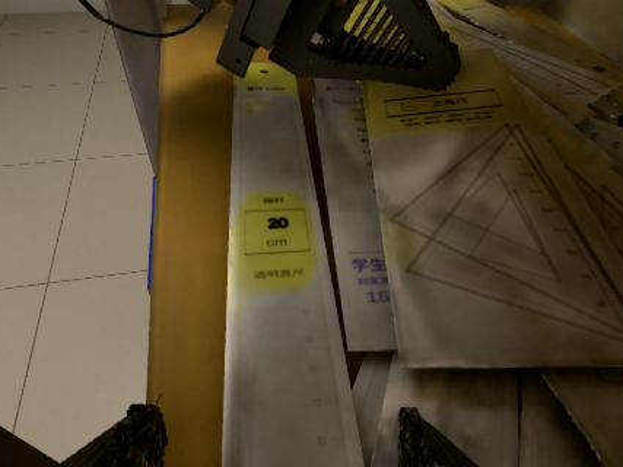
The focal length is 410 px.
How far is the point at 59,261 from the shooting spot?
4.195 ft

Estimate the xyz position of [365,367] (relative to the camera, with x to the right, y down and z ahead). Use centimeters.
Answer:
(1.7, 4.2, 13.2)

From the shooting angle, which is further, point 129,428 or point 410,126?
point 410,126

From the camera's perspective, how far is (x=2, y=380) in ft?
3.372

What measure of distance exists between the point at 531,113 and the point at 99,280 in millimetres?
1307

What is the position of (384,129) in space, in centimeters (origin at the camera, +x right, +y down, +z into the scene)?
(3.5, -5.0, 19.9)

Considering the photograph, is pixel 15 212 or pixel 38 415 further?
pixel 15 212

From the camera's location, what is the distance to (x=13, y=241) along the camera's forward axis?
1.318 meters

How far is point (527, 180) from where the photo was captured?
0.543 ft

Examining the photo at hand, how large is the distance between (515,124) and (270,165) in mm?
112

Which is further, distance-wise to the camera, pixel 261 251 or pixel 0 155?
pixel 0 155

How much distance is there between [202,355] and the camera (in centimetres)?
13.3

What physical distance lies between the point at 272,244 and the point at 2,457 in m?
0.322

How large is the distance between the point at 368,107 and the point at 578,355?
14.4cm

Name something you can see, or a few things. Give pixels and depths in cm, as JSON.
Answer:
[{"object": "long ruler packet", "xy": [285, 330], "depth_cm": 13.4}, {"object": "set square packet", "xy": [560, 72], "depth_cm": 22.8}]

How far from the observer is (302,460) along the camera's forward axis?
0.109 metres

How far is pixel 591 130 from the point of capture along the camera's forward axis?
0.669 feet

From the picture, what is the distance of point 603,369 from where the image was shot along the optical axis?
0.121 m
